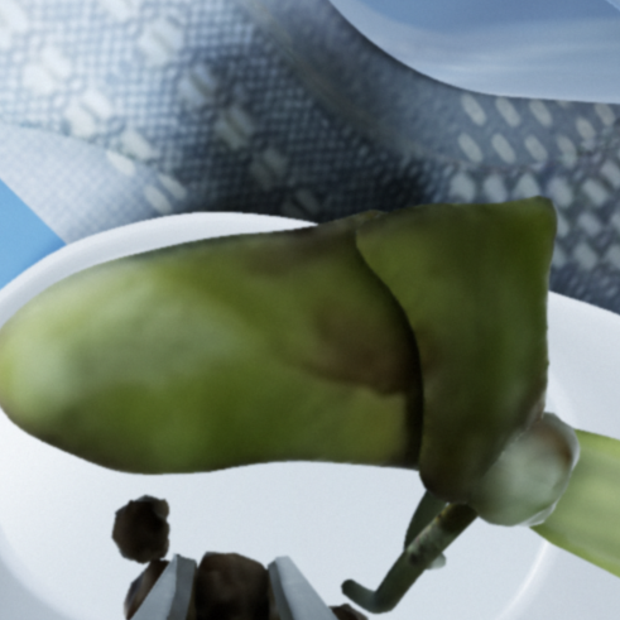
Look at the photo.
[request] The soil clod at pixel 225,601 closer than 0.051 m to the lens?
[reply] no
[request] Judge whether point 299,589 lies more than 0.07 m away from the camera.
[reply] yes
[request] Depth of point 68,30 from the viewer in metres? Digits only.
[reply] 0.150
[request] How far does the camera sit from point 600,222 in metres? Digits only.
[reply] 0.194
